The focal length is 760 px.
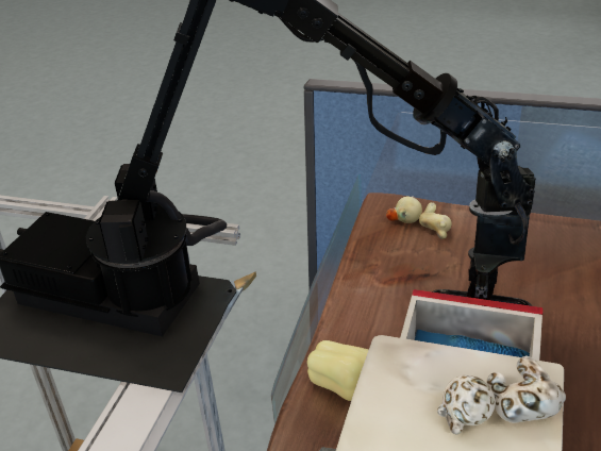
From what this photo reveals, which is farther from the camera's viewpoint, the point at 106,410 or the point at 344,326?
the point at 344,326

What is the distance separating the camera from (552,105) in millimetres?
987

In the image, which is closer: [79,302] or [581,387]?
[581,387]

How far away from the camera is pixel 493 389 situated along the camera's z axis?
0.55m

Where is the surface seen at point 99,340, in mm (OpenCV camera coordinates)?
(-205, 118, 777)

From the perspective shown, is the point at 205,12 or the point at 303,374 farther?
the point at 303,374

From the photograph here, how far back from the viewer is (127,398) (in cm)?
71.5

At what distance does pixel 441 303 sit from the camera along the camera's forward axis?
2.236ft

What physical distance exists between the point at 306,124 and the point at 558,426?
2.137 feet

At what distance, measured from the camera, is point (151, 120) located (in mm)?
676

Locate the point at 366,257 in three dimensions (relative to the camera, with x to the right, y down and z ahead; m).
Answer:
(0.076, 0.038, 0.880)

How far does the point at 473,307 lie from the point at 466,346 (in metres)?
0.04

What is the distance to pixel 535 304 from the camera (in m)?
0.80

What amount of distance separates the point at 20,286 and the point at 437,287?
17.54 inches

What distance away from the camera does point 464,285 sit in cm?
83.0

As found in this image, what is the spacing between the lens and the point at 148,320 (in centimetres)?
76.4

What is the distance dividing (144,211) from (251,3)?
0.28 m
